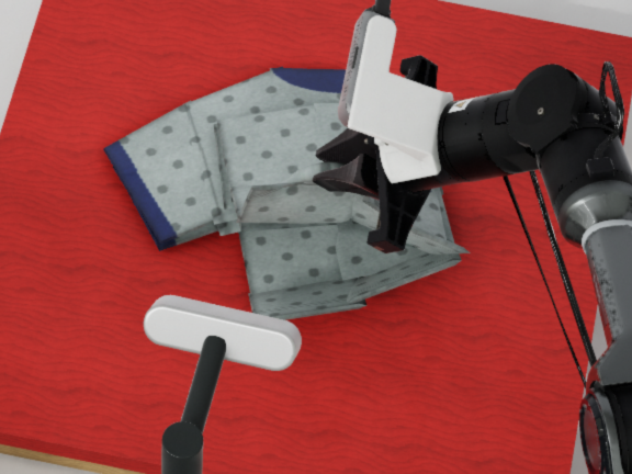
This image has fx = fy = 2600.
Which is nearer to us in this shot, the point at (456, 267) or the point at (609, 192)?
the point at (609, 192)
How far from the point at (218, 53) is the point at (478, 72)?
0.21 metres
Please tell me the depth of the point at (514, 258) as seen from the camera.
2.05 metres
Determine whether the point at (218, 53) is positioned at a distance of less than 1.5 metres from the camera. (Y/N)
N
